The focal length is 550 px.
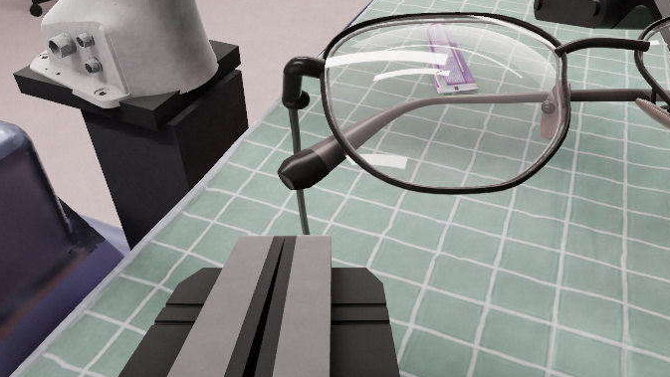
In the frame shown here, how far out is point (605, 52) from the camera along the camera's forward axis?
73.2 centimetres

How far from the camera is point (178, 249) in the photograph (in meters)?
0.46

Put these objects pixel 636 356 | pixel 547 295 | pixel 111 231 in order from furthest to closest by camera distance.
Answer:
1. pixel 111 231
2. pixel 547 295
3. pixel 636 356

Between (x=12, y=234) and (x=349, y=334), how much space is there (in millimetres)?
609

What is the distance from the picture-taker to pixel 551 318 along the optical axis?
1.301ft

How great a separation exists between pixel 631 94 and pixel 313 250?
9.4 cm

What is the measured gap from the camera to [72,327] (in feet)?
1.30

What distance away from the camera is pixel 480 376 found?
0.36 metres

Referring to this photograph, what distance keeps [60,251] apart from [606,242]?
0.58 metres

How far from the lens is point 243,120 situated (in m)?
0.74

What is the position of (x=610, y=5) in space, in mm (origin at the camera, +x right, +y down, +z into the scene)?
(82, -55, 162)

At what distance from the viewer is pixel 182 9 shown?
58.7 centimetres

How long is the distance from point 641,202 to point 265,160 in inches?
14.04

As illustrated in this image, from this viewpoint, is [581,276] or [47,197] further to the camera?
[47,197]

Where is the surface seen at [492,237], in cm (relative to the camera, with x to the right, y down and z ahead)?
(13.4, 4.2, 46.4)

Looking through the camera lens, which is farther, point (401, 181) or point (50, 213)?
point (50, 213)

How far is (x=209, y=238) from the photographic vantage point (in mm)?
465

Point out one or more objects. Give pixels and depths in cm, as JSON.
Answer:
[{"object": "wire rimmed eyeglasses", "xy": [469, 130], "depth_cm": 10.4}]
